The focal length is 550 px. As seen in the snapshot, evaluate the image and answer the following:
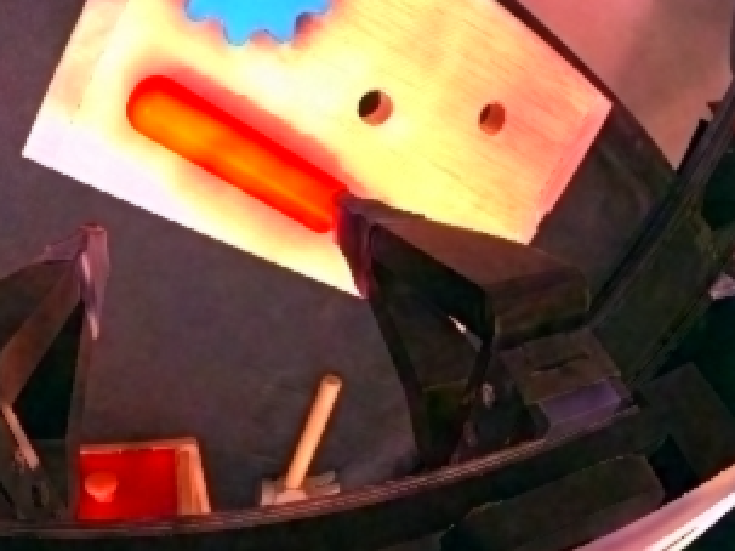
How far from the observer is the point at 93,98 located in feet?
0.49

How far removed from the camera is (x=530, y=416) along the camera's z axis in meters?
0.08

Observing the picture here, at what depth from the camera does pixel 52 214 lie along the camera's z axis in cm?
28.7

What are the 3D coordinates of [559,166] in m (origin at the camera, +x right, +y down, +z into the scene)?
(0.086, -0.043, 0.229)

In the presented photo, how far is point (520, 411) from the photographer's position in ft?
0.27

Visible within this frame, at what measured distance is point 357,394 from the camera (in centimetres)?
45.5

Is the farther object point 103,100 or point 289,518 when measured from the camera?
point 103,100

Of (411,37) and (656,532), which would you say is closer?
(656,532)

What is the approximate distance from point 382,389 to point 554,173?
10.93 inches

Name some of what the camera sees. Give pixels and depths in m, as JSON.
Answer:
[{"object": "hammer", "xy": [265, 496], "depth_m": 0.463}]

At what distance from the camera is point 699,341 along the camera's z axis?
569 mm

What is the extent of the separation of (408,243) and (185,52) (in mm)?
98

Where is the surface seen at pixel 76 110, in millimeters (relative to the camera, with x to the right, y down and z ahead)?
(-92, -52, 149)

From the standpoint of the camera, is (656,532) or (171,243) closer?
(656,532)

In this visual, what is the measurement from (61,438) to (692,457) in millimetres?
115

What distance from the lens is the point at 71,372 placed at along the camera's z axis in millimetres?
106

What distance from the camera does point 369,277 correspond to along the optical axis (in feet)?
0.46

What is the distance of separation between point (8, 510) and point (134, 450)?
1.266 feet
